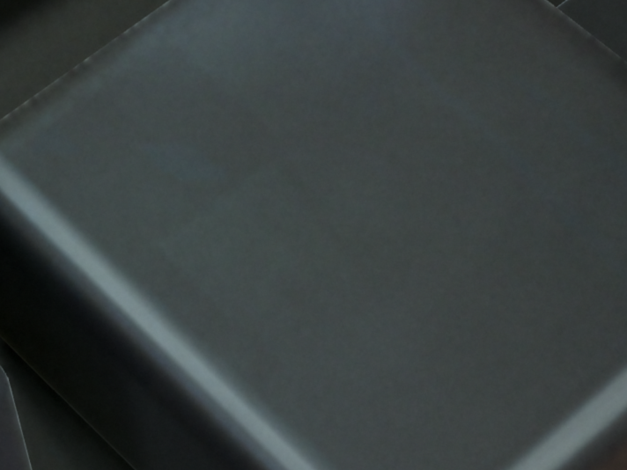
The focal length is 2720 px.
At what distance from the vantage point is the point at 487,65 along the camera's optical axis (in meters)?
0.452

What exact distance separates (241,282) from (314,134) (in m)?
0.031

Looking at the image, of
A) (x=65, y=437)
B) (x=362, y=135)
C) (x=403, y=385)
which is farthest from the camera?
(x=65, y=437)

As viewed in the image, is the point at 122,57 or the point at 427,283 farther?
the point at 122,57

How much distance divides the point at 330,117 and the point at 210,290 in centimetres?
3.9

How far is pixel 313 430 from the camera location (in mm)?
414

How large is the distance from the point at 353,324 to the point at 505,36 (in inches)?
2.45

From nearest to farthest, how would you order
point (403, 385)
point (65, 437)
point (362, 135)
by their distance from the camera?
point (403, 385) < point (362, 135) < point (65, 437)

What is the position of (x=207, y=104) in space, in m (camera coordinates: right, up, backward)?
(-0.018, 0.022, -0.450)

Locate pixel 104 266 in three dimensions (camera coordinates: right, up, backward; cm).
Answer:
(-3.3, -0.5, -43.2)

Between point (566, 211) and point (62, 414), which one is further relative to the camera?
point (62, 414)

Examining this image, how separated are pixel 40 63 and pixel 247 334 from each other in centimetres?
11.6

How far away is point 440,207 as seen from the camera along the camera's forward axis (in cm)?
43.6

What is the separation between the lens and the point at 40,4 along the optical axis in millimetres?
529

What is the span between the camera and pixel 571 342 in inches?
16.57

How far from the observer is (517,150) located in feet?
1.450

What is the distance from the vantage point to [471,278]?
428mm

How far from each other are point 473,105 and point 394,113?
0.51 inches

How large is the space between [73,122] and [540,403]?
93 millimetres

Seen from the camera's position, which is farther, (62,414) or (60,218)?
(62,414)

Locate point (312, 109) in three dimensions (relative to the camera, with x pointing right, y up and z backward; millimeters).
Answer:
(0, 21, -448)

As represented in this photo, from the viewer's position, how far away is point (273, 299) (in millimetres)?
427

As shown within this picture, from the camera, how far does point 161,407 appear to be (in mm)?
426
